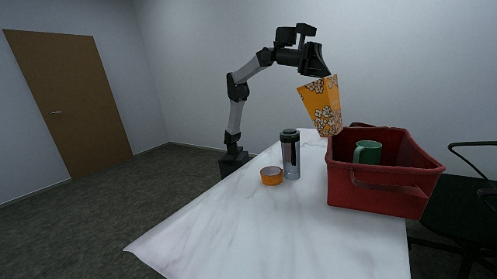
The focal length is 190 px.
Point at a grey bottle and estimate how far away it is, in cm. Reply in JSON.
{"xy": [286, 139], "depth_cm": 72.4}
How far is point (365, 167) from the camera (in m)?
0.49
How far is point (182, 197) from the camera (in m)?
2.08
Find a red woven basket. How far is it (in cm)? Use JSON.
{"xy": [402, 173], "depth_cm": 46.5}
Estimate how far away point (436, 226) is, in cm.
83.9
